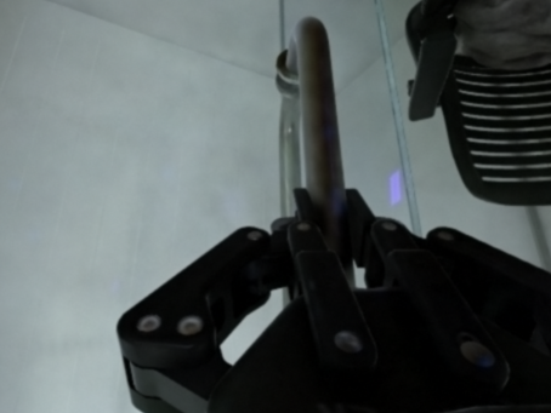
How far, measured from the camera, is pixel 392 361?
78 mm

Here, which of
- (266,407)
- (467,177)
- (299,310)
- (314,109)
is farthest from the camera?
(467,177)

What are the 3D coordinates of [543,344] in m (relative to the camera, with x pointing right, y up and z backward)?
(0.070, -0.036, -0.093)

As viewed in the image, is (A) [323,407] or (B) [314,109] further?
(B) [314,109]

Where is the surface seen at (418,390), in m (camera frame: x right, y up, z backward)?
(0.029, -0.037, -0.072)

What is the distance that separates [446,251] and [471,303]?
0.079 feet

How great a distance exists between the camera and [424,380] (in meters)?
0.074

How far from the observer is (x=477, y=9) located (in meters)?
0.651

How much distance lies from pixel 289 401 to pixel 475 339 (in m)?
0.041

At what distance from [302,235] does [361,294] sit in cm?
3.1

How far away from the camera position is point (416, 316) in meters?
0.087

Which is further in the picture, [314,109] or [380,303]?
[314,109]

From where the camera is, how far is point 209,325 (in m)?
0.083

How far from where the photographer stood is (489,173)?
0.689 m

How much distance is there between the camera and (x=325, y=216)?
0.152 m

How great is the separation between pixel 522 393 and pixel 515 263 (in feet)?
0.159

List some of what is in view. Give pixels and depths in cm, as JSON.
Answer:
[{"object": "black office chair", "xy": [441, 59], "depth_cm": 54.6}]

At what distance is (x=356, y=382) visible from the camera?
7.1 cm
